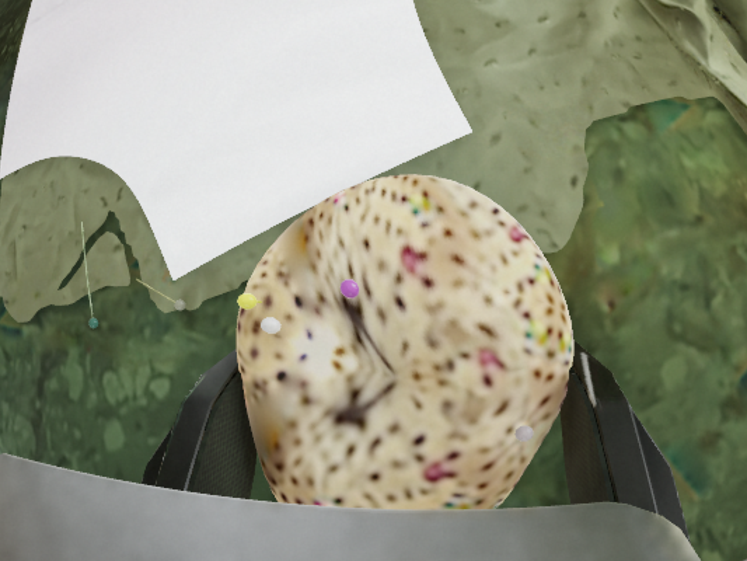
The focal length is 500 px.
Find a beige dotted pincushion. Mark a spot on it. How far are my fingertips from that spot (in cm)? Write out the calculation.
Where the fingertips would meet: at (409, 351), depth ≈ 12.3 cm
Beige dotted pincushion: at (348, 359), depth ≈ 10.3 cm
Forward = object depth − fingertip depth = 10.3 − 12.3 = -2.0 cm
Right of the fingertips ≈ -1.2 cm
Down from the fingertips ≈ -0.1 cm
Total distance = √(forward² + right² + down²) = √((-2.0)² + (-1.2)² + (-0.1)²) = 2.3 cm
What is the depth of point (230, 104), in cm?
16.5
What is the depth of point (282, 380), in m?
0.102
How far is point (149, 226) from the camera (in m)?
0.162
